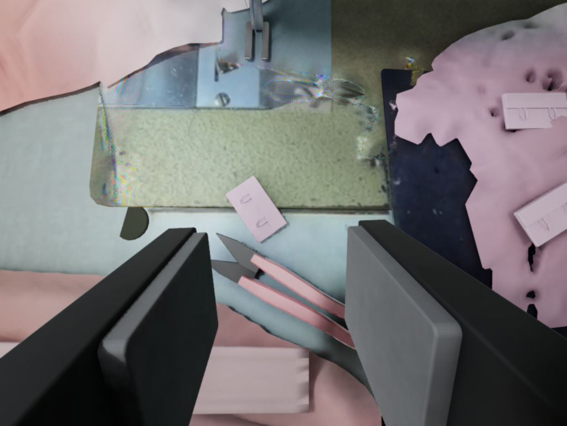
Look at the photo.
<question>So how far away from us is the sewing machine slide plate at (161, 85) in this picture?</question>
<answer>Looks like 6.2 in.</answer>
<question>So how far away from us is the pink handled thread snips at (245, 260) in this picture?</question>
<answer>Looks like 5.5 in.</answer>
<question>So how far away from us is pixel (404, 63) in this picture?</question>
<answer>Looks like 6.5 in.</answer>
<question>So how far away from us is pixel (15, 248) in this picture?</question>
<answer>Looks like 5.7 in.</answer>
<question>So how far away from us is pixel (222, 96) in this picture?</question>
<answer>Looks like 6.2 in.</answer>
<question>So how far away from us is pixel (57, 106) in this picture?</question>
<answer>Looks like 6.2 in.</answer>
